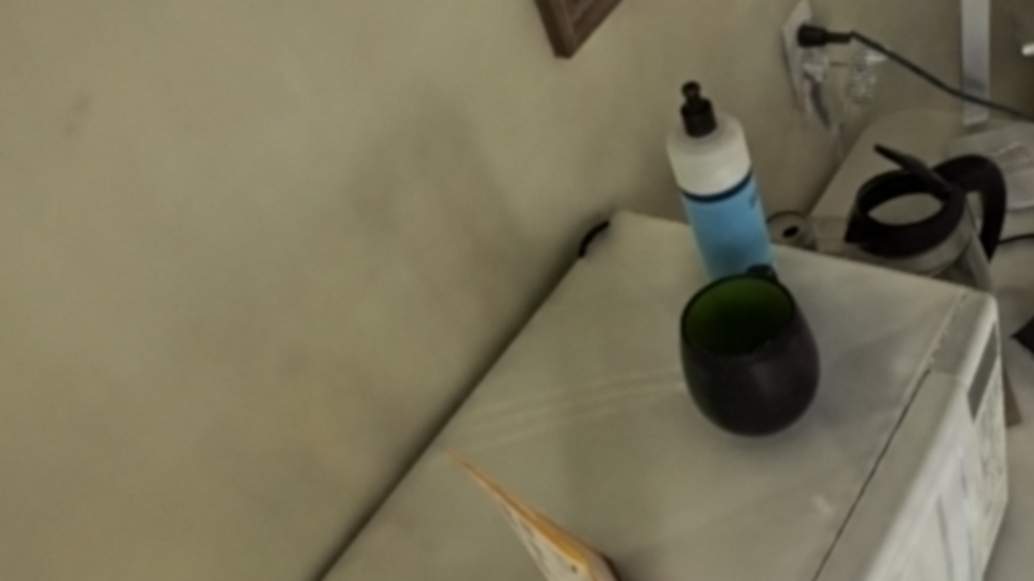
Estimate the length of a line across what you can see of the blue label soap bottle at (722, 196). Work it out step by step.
True span ≈ 5.8 cm
Endpoints: (685, 206), (755, 188)
Span in pixels = √((755 − 685)² + (206 − 188)²) = 72 px
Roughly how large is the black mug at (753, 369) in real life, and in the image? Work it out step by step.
True span ≈ 12.6 cm
Endpoints: (716, 279), (780, 432)
Span in pixels = √((780 − 716)² + (432 − 279)²) = 166 px
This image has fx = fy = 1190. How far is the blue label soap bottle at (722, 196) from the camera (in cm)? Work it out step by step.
Distance from the camera = focal length × true span / span in pixels = 1190 × 5.8 / 72 = 95.9 cm
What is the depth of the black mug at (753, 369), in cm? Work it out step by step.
Distance from the camera = focal length × true span / span in pixels = 1190 × 12.6 / 166 = 90.3 cm
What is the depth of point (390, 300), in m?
0.946
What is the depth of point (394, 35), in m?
0.890
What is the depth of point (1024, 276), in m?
1.408
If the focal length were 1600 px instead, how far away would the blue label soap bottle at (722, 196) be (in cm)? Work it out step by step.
Distance from the camera = focal length × true span / span in pixels = 1600 × 5.8 / 72 = 128.9 cm
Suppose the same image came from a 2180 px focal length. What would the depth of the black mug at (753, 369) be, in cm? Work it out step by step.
Distance from the camera = focal length × true span / span in pixels = 2180 × 12.6 / 166 = 165.5 cm
